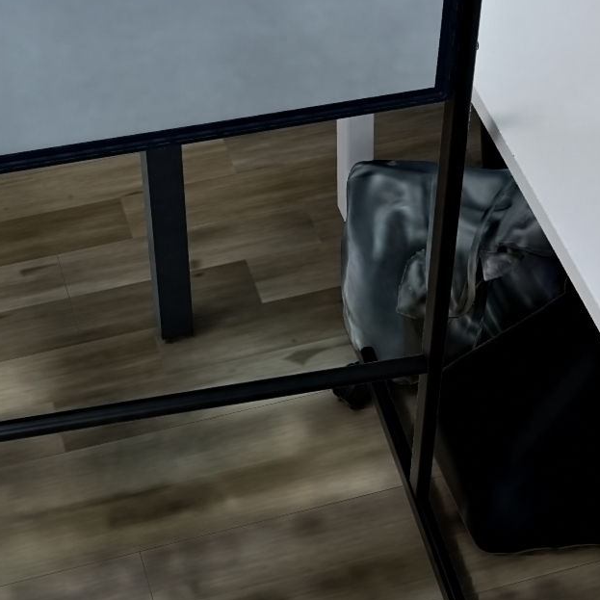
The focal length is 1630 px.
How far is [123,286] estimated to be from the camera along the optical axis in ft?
8.634

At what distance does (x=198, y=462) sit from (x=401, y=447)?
0.310 m

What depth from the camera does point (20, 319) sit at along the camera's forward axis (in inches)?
101.73

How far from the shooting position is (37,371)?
2.513 meters

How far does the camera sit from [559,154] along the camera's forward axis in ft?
5.671

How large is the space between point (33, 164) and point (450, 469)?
0.918 metres

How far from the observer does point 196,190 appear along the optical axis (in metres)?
2.780

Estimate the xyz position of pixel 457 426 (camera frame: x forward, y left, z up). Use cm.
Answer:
(227.5, -22.1, -17.6)

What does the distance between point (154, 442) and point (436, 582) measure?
1.550ft

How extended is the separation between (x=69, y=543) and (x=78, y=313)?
1.425 ft

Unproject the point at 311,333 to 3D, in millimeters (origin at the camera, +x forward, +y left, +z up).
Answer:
(2566, -18, -53)

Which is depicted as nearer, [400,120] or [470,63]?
[470,63]

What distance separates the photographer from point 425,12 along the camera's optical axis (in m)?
1.615

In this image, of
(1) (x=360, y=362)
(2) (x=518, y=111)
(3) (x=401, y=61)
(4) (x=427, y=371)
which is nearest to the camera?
(3) (x=401, y=61)

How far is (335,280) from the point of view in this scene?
8.668 feet

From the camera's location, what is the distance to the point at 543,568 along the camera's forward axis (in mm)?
2279

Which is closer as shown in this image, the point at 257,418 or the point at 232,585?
the point at 232,585
